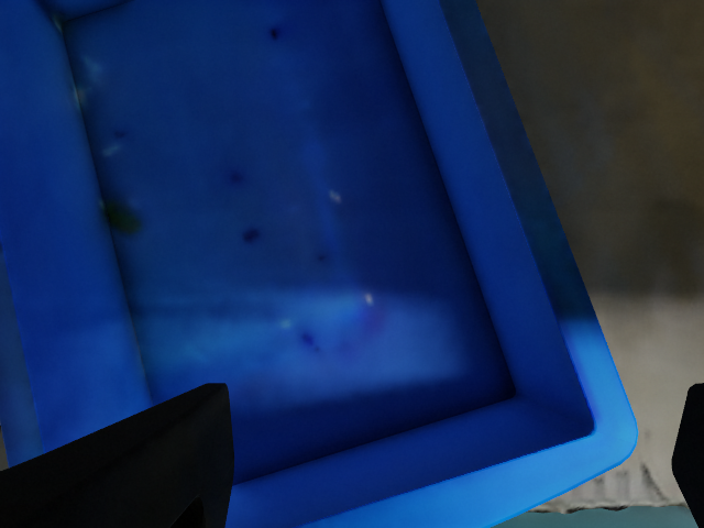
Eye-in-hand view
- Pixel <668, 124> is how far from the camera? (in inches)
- 7.4 in
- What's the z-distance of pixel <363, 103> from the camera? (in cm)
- 18.8 cm
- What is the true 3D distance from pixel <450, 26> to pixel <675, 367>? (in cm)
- 13.2 cm
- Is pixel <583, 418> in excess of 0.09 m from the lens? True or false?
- true
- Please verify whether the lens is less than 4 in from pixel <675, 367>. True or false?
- false
